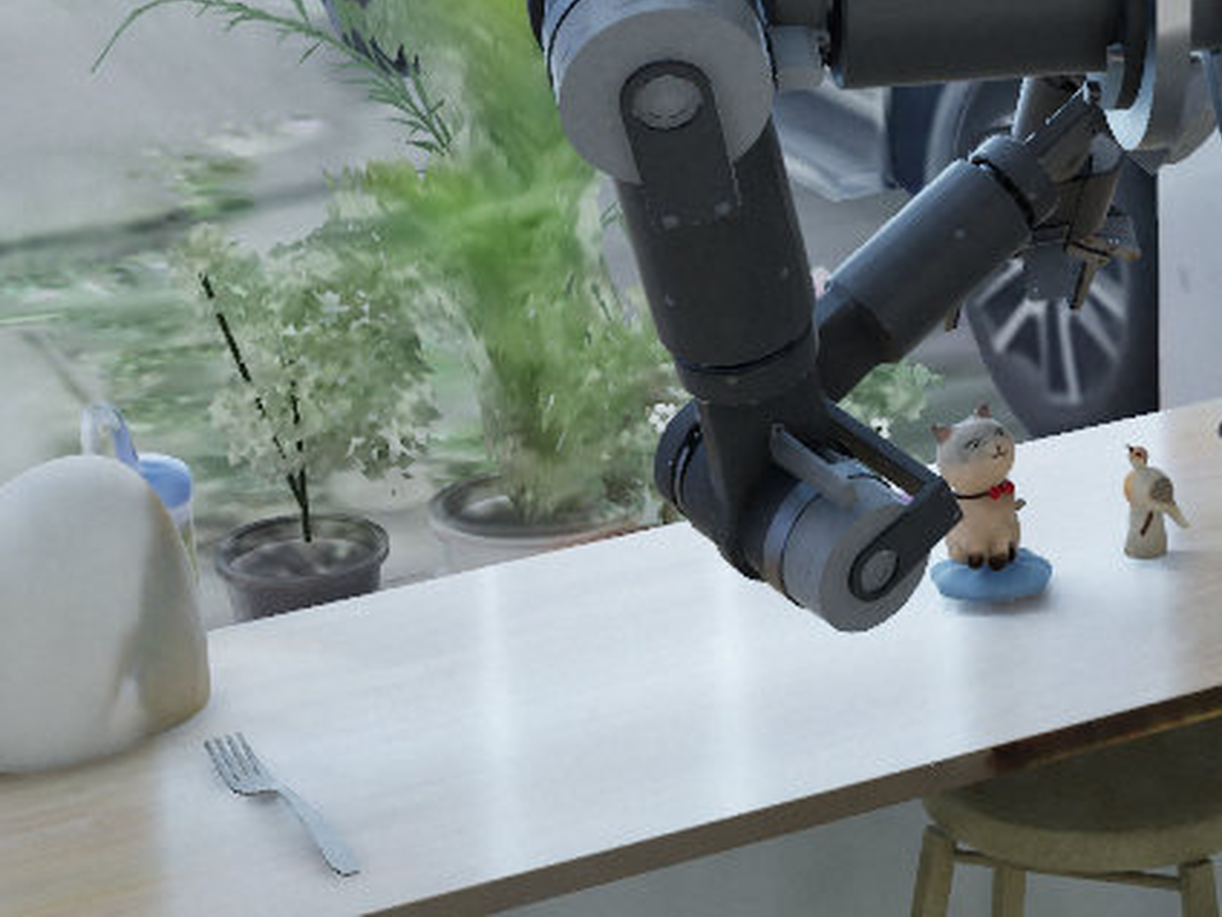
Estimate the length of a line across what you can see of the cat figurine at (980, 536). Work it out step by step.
True size ~ 11.1 cm
Opposite edges: (947, 426), (999, 599)
Apparent size = sqrt((999 - 947)**2 + (599 - 426)**2) = 181 px
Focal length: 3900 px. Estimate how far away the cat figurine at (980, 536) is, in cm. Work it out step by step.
Distance from the camera = focal length * true size / apparent size = 3900 * 11.1 / 181 = 239.2 cm
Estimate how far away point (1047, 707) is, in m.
2.246
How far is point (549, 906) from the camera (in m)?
2.561
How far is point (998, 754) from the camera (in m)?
2.203
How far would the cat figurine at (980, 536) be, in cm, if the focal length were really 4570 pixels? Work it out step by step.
Distance from the camera = focal length * true size / apparent size = 4570 * 11.1 / 181 = 280.3 cm
